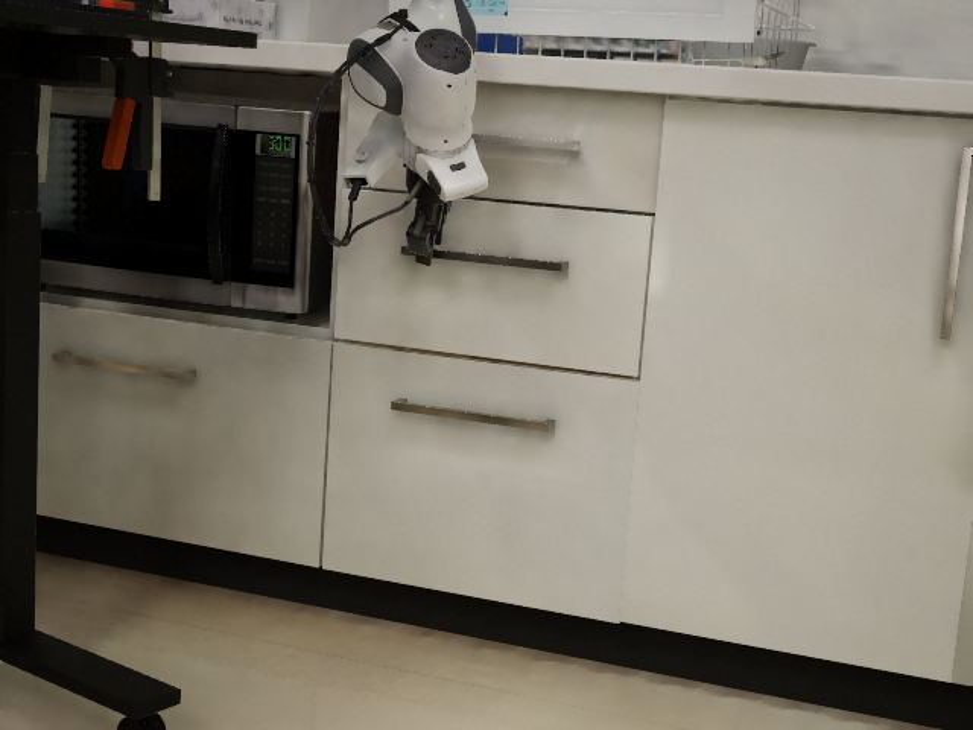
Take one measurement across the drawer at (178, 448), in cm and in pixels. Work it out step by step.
Physical size: about 34.4 cm
Edges: (166, 538), (195, 322)
Size in the image = sqrt((195 - 166)^2 + (538 - 322)^2) = 218 px
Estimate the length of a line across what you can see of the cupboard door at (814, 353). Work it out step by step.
Physical size: about 71.5 cm
Edges: (788, 652), (836, 111)
Size in the image = sqrt((836 - 788)^2 + (652 - 111)^2) = 543 px
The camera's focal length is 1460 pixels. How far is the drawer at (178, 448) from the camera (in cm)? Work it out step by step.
Distance = focal length * physical size / size in the image = 1460 * 34.4 / 218 = 230.4 cm
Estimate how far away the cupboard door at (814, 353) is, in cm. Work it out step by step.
Distance = focal length * physical size / size in the image = 1460 * 71.5 / 543 = 192.2 cm
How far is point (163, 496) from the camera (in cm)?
225.8
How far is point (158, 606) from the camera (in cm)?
224.0
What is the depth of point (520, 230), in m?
2.004
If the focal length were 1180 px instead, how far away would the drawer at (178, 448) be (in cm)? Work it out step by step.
Distance = focal length * physical size / size in the image = 1180 * 34.4 / 218 = 186.2 cm
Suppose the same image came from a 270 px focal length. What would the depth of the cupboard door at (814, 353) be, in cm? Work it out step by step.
Distance = focal length * physical size / size in the image = 270 * 71.5 / 543 = 35.6 cm
